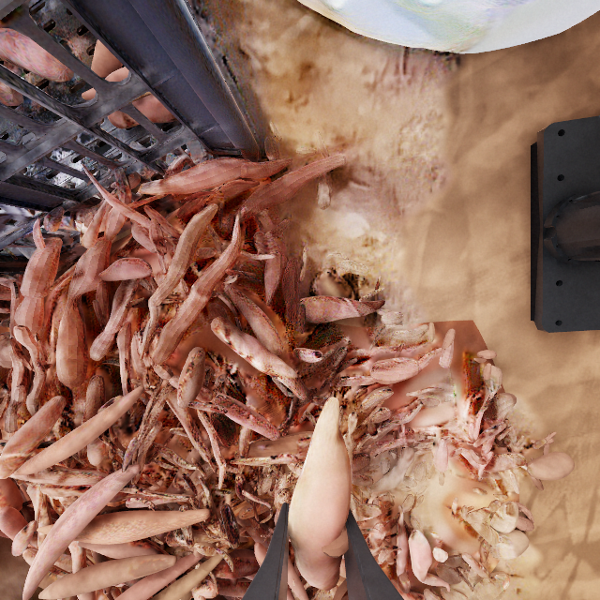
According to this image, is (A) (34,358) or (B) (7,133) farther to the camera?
(B) (7,133)

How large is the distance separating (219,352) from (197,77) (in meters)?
0.219

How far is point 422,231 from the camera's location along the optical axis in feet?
0.914

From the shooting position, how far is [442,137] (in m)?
0.266

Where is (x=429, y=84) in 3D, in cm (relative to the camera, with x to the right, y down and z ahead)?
(13.3, -22.0, 26.1)

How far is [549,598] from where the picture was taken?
1.022ft

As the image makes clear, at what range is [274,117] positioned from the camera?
282mm

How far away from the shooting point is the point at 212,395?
0.259m

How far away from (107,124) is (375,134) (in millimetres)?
304

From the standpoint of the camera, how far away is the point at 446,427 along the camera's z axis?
300mm

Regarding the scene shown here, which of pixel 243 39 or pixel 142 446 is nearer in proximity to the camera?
pixel 142 446

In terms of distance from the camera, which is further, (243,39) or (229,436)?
(243,39)

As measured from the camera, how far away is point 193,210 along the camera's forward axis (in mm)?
254

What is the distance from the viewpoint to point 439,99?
262 millimetres

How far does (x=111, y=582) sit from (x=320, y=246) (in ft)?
1.209

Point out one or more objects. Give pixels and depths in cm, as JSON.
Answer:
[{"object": "root", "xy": [322, 534], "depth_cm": 10.2}]

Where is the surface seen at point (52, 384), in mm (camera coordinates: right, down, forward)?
(-251, 86, 260)

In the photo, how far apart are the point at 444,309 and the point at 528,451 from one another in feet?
0.629
